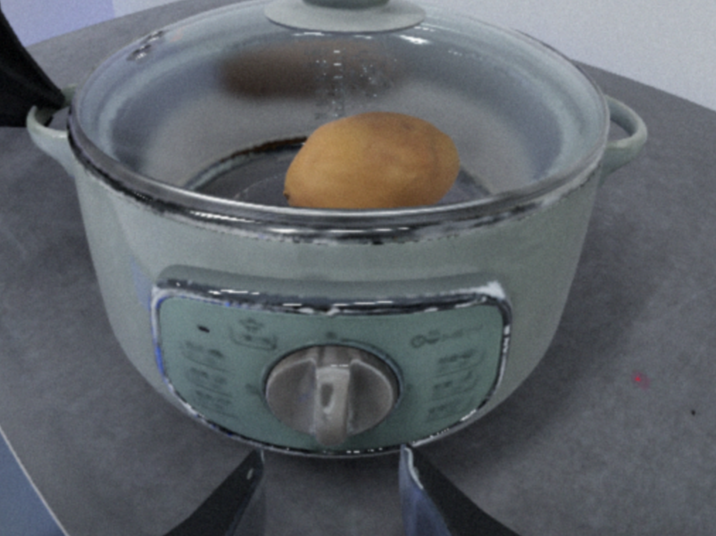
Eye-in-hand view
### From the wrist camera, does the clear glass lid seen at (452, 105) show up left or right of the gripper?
Right.

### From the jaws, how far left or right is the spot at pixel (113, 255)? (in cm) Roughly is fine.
Estimate: 7 centimetres to the left.

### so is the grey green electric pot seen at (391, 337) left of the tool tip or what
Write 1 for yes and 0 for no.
0

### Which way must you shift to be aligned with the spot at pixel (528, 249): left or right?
Should be right.

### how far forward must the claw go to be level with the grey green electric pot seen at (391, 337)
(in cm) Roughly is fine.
Looks like 2 centimetres.

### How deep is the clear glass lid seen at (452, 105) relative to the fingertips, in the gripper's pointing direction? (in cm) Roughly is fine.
5 centimetres from the fingertips.

